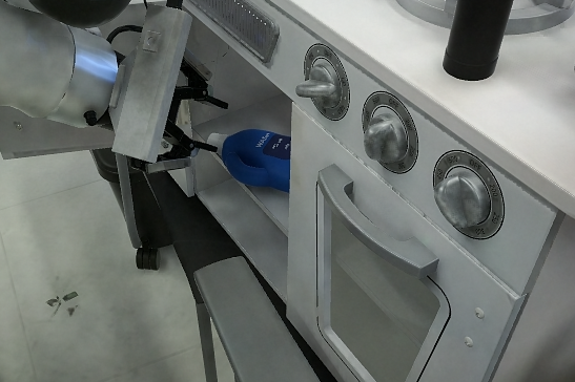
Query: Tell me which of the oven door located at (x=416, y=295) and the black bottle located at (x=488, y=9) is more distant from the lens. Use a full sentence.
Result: Depth comparison of the oven door located at (x=416, y=295) and the black bottle located at (x=488, y=9): the farther is the oven door.
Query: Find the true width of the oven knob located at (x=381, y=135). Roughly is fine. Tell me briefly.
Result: The oven knob located at (x=381, y=135) measures 3 cm across.
